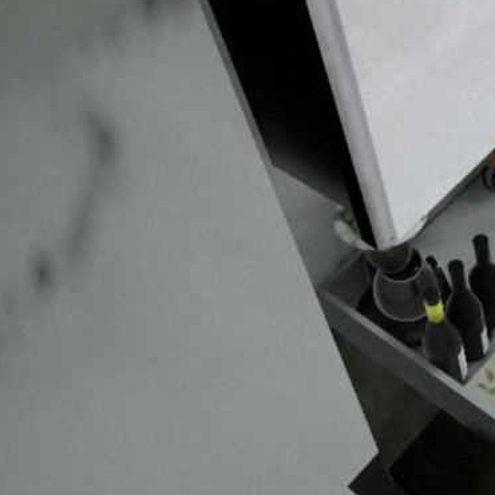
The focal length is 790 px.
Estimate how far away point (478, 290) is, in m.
1.61
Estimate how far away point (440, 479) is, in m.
2.38
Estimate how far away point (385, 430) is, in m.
2.32
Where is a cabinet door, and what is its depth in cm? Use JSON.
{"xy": [436, 23], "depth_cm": 117.0}
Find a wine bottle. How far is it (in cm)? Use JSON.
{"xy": [442, 339], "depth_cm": 154.1}
